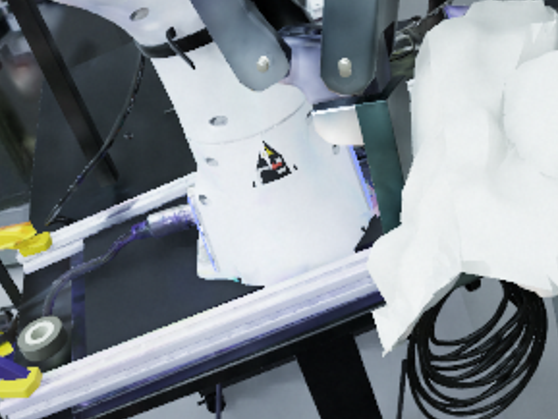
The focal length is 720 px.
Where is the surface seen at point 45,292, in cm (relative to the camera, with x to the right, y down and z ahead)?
(-26.3, 9.4, 78.4)

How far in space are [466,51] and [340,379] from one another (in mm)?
676

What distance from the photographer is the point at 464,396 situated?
1647mm

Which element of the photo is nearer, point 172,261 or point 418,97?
point 418,97

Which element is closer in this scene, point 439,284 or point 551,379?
point 439,284

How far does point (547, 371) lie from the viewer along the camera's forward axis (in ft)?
5.395

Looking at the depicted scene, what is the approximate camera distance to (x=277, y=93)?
56.0 cm

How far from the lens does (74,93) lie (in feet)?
2.935

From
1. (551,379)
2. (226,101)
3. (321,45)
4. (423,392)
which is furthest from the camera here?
(551,379)

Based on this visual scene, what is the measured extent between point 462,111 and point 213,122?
0.431 metres

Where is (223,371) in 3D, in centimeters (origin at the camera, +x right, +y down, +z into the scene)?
(-4.8, 13.6, 60.7)

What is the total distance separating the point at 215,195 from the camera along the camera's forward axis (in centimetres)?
61.5

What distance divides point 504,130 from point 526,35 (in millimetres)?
23

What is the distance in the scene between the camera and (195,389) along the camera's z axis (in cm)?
61.0

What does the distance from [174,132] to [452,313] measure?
1.078 meters

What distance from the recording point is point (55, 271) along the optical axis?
816mm

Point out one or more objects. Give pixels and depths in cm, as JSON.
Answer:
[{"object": "crumpled white tissue", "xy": [533, 182], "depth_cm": 13.9}]

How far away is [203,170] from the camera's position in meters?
0.612
